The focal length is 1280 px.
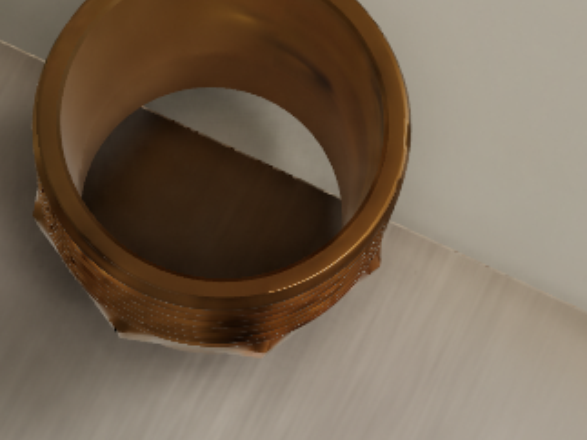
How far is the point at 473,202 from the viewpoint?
15.5cm

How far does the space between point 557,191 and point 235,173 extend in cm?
4.1

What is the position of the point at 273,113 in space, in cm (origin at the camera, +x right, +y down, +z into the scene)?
(-0.2, -1.3, 15.5)

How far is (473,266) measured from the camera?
0.468 feet

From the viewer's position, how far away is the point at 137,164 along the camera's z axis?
142mm

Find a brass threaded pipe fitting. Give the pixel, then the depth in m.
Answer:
[228, 42], 0.125 m

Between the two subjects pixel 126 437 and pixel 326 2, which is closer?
pixel 326 2

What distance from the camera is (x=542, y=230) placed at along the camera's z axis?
15.5cm

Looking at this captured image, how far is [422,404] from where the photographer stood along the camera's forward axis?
139mm

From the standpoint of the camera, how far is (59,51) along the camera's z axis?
0.104 m

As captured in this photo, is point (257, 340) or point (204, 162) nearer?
point (257, 340)

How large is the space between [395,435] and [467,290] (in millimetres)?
18

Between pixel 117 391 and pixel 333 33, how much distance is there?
0.158 ft

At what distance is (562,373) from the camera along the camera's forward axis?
141 mm

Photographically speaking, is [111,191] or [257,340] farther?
[111,191]

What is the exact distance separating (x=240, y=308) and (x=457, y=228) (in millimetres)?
58

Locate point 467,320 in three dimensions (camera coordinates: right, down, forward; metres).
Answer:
(0.019, 0.011, 0.141)

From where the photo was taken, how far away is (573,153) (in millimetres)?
157
